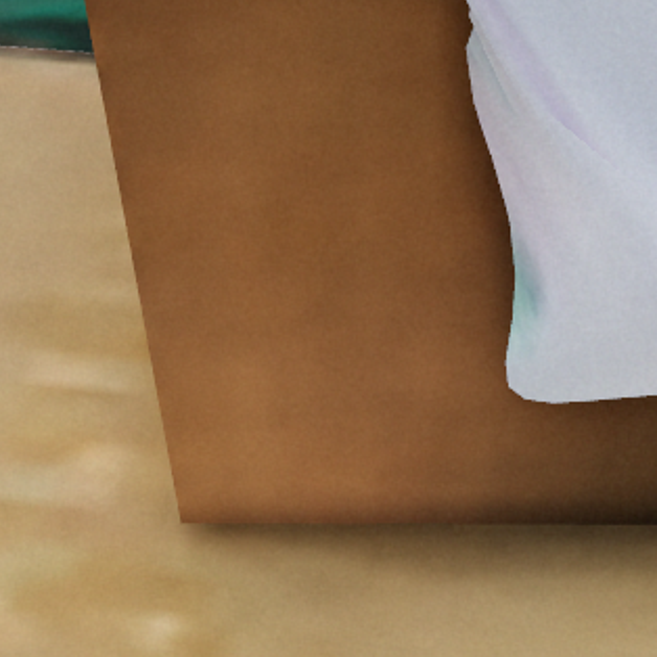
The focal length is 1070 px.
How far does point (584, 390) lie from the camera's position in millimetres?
143

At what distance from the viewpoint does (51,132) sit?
0.248 m

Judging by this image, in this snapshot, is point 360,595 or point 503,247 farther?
point 360,595

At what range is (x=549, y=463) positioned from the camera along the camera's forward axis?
6.31 inches

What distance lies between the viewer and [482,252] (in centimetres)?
13.0

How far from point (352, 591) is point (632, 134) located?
86 mm

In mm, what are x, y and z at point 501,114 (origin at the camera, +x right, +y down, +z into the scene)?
(18, -22, 113)

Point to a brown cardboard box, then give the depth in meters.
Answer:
(331, 206), 0.126 meters

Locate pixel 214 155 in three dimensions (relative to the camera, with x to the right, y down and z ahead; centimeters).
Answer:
(-1.3, -1.9, 12.1)

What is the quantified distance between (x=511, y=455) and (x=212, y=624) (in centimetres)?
5.1

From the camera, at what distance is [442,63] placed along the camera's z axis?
11.2cm

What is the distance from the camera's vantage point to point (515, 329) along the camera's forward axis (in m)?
0.139

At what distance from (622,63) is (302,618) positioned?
0.312 feet

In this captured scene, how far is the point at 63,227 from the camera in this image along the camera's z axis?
0.737 ft

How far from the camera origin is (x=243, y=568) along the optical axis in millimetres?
166

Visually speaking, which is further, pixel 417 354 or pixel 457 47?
pixel 417 354

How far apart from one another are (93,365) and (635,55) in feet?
0.406

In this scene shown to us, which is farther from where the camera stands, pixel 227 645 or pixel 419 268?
pixel 227 645
